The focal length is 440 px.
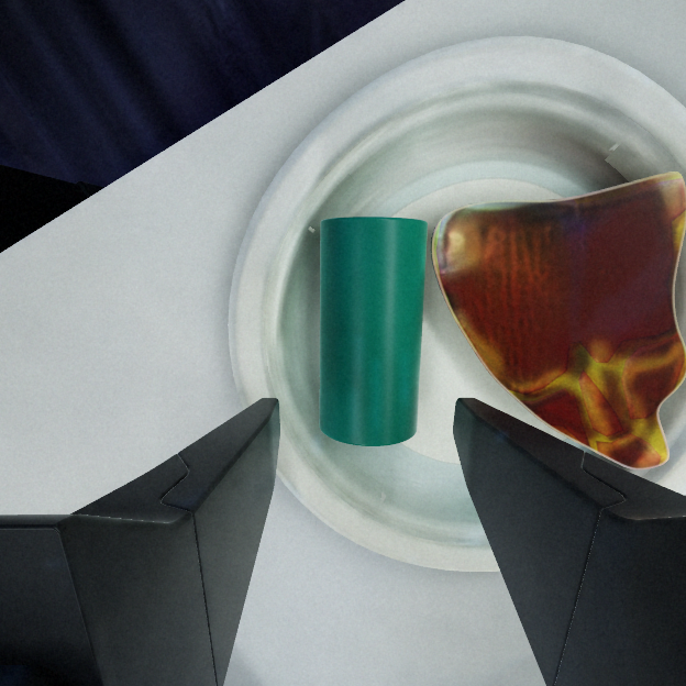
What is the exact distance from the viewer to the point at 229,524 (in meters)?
0.070

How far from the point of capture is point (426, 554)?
0.137 m

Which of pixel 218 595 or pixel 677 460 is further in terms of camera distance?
pixel 677 460

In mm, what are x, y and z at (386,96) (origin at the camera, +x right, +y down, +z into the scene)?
(11, -64, 114)

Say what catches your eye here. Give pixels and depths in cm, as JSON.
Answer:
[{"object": "green cylinder", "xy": [353, 262], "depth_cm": 11.0}, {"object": "toy steak", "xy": [579, 349], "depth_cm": 12.2}]

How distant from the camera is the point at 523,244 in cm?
12.0

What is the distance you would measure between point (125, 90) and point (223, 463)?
995mm

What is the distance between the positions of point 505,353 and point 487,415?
0.126 ft

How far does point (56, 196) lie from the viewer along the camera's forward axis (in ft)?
1.369

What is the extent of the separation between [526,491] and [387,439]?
0.048m

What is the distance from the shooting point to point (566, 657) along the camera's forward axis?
0.215ft

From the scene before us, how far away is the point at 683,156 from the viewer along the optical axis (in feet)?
0.376

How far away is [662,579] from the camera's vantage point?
0.158 feet

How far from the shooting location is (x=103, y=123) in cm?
84.9

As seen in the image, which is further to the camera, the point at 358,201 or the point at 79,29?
the point at 79,29

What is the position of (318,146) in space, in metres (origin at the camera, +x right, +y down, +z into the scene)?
(-0.007, -0.052, 0.118)

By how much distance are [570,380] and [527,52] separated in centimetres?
8.7

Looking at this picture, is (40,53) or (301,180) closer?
(301,180)
